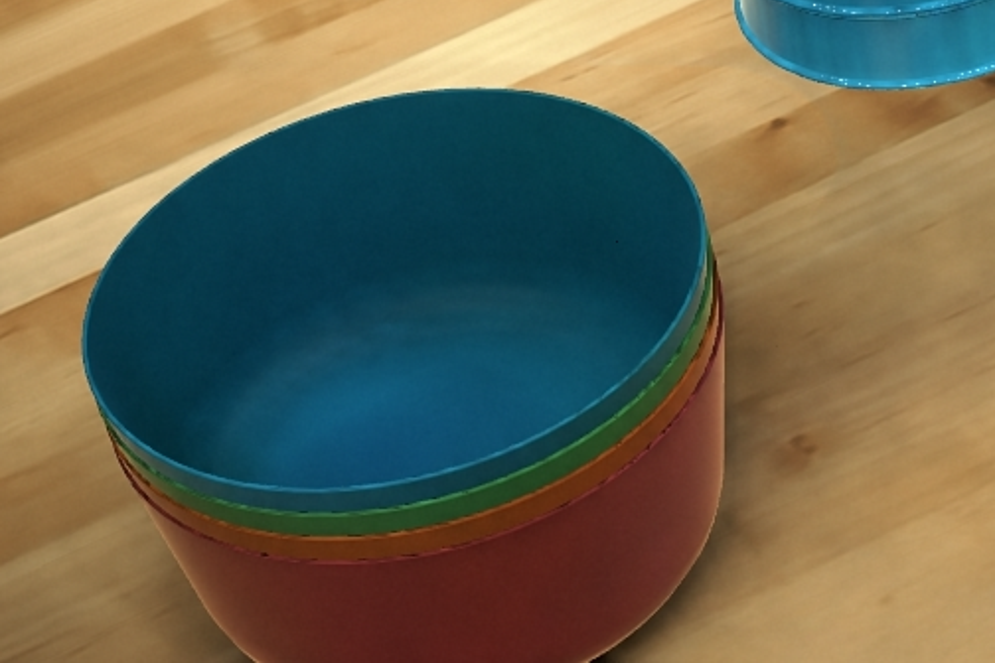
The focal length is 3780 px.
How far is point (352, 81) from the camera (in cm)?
87.3
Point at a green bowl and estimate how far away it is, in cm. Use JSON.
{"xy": [648, 399], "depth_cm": 66.8}
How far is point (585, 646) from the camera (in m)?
0.691
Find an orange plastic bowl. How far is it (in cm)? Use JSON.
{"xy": [332, 547], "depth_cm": 66.0}
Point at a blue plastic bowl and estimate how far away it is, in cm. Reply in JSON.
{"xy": [389, 231], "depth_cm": 75.6}
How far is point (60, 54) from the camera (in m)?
0.904
